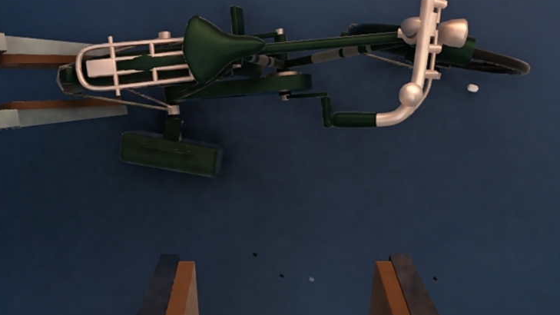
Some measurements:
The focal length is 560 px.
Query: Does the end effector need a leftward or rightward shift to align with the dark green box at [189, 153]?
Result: left
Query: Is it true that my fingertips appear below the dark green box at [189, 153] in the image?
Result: yes
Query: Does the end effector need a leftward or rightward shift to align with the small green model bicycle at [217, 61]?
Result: left
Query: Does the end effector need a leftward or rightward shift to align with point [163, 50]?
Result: left
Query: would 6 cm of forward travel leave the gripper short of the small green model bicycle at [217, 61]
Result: yes
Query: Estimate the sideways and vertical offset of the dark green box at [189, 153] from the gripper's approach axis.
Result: 36 mm to the left / 21 mm down
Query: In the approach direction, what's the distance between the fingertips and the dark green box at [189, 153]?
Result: 127 mm
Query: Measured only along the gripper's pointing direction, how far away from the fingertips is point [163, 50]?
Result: 97 mm
